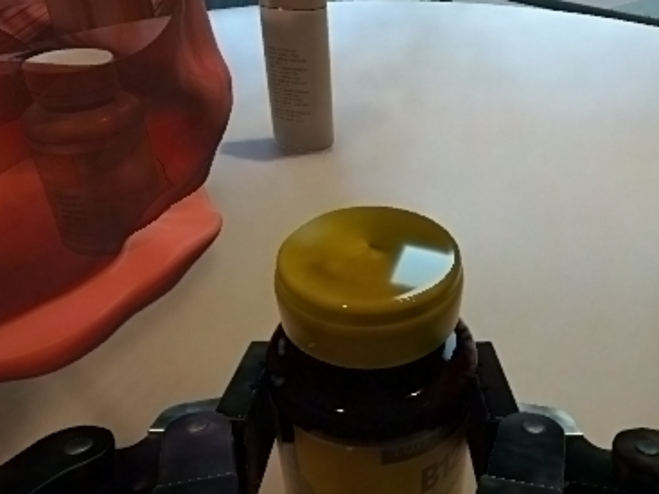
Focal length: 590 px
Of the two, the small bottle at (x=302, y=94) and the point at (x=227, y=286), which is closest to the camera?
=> point at (x=227, y=286)
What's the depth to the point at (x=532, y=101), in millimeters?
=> 488
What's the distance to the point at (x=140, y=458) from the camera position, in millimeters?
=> 111
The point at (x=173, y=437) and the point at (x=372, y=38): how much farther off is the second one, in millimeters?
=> 565
